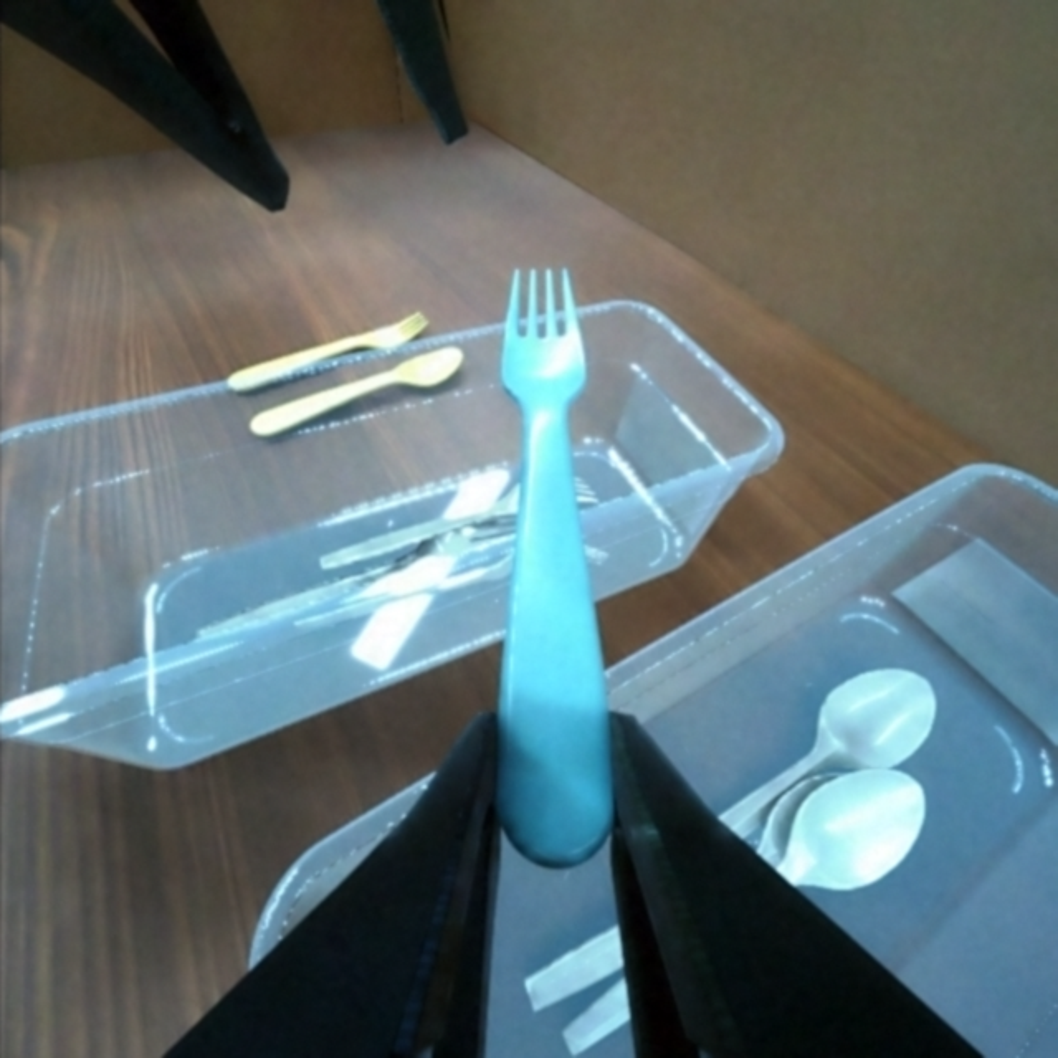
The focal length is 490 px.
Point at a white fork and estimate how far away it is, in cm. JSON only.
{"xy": [509, 505], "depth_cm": 29.1}
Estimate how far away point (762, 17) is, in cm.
37.6
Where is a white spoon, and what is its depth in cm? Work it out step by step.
Location: (835, 838)
Edge pixels: (832, 889), (878, 769)
Span in pixels = sqrt((878 - 832)^2 + (889 - 769)^2) = 129 px
Real span: about 5.0 cm
Depth = focal length * real span / span in pixels = 490 * 5.0 / 129 = 19.0 cm
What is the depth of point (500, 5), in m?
0.606
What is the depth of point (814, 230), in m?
0.404
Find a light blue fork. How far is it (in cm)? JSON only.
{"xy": [548, 759], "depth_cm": 8.7}
